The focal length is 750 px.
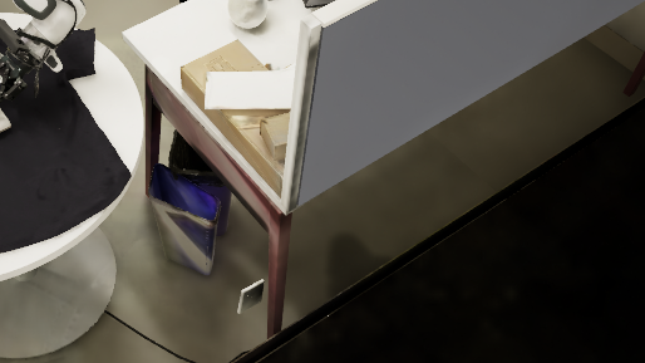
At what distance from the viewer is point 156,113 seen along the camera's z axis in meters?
2.26

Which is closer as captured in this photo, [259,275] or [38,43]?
[38,43]

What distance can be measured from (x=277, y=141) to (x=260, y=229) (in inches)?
36.97

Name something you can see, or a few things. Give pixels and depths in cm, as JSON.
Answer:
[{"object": "bin", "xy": [177, 226], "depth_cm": 230.4}, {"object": "cardboard box", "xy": [242, 130], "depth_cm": 182.9}]

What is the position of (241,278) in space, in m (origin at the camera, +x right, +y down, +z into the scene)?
(-0.272, 0.325, 2.513)

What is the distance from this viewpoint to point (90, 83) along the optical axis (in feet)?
6.50

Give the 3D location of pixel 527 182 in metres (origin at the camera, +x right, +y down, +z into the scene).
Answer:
(0.727, 0.012, 2.873)

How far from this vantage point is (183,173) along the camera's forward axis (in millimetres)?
2281

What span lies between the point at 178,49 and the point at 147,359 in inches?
37.78

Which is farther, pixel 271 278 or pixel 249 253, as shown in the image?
pixel 249 253

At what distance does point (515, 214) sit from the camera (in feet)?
9.20

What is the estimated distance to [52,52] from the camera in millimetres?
1815

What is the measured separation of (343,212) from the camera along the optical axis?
2727 millimetres

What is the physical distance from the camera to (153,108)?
7.305 feet

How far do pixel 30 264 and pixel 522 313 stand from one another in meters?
1.62

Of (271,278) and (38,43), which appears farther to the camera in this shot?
(271,278)

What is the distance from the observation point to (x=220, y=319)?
2.41 metres

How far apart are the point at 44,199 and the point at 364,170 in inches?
54.78
